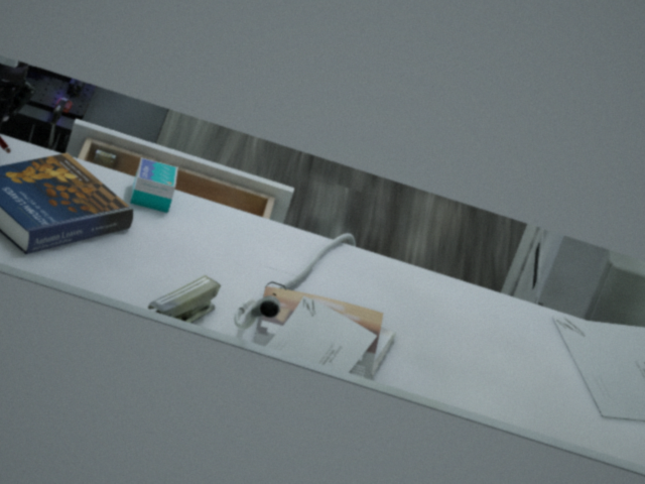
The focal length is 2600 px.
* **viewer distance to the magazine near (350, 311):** 4.53 m
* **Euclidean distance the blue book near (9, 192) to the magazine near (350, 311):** 0.63 m
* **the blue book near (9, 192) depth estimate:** 4.51 m
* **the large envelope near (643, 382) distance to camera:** 4.67 m
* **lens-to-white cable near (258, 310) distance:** 4.18 m
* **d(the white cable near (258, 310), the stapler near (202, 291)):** 0.24 m
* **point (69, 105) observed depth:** 5.13 m
